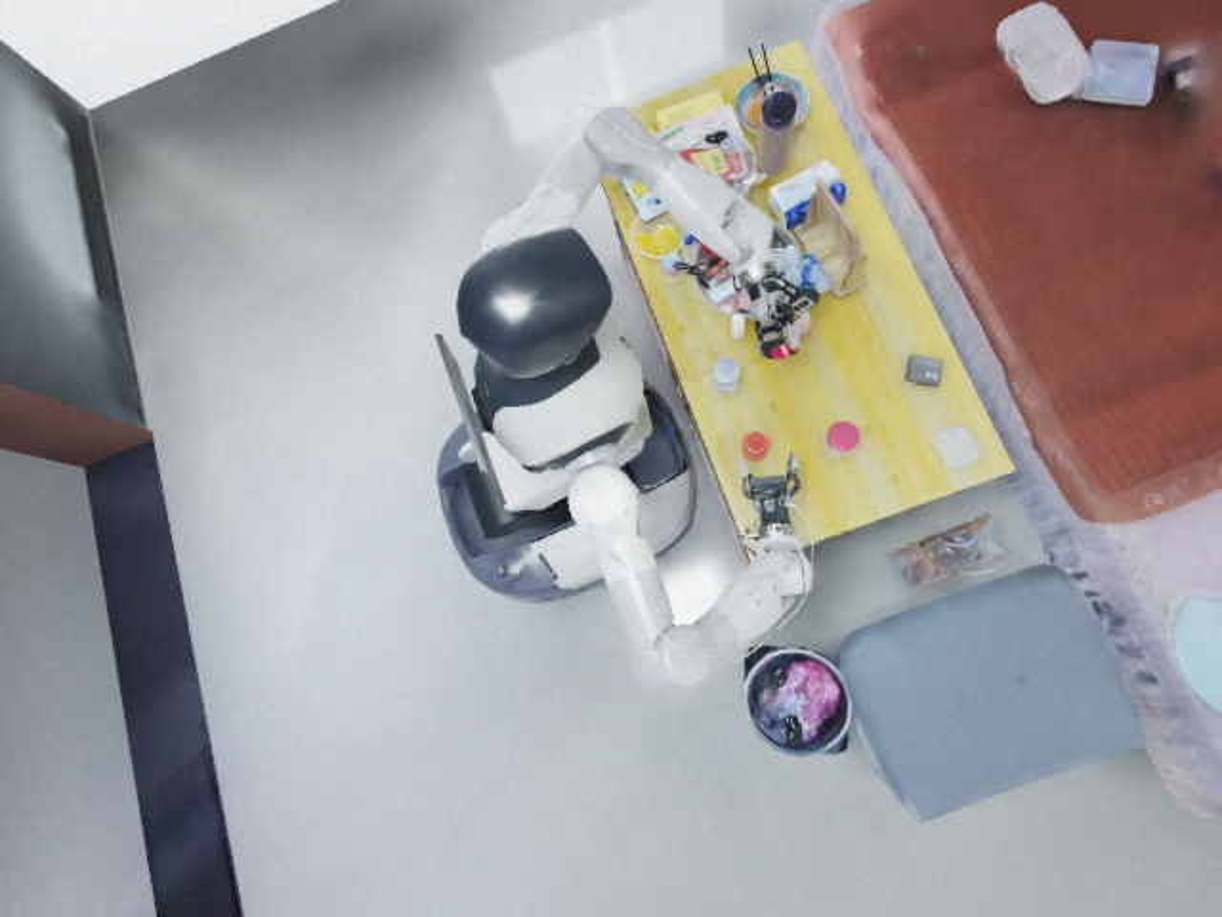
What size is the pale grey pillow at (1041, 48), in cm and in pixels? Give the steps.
Physical span ≈ 26.7 cm
Edge pixels: (1017, 11), (1070, 93)
Span in the image = √((1070 − 1017)² + (93 − 11)²) = 98 px
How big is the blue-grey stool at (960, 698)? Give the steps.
Physical span ≈ 63.1 cm
Edge pixels: (859, 734), (1112, 646)
Span in the image = √((1112 − 859)² + (734 − 646)²) = 268 px
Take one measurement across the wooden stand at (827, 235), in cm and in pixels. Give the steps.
Physical span ≈ 22.8 cm
Edge pixels: (807, 203), (860, 286)
Span in the image = √((860 − 807)² + (286 − 203)²) = 98 px
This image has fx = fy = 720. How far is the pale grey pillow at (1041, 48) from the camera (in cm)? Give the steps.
Distance = focal length × physical span ÷ span in the image = 720 × 26.7 ÷ 98 = 196.2 cm
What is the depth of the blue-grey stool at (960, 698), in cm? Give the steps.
Distance = focal length × physical span ÷ span in the image = 720 × 63.1 ÷ 268 = 169.5 cm
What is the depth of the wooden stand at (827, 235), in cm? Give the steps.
Distance = focal length × physical span ÷ span in the image = 720 × 22.8 ÷ 98 = 167.5 cm
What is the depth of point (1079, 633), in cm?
172.7
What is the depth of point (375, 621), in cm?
237.4
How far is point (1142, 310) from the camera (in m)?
1.802
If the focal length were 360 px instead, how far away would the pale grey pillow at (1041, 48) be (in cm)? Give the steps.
Distance = focal length × physical span ÷ span in the image = 360 × 26.7 ÷ 98 = 98.1 cm
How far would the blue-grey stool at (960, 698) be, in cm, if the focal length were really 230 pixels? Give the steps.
Distance = focal length × physical span ÷ span in the image = 230 × 63.1 ÷ 268 = 54.2 cm
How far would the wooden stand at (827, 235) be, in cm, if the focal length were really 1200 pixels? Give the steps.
Distance = focal length × physical span ÷ span in the image = 1200 × 22.8 ÷ 98 = 279.2 cm
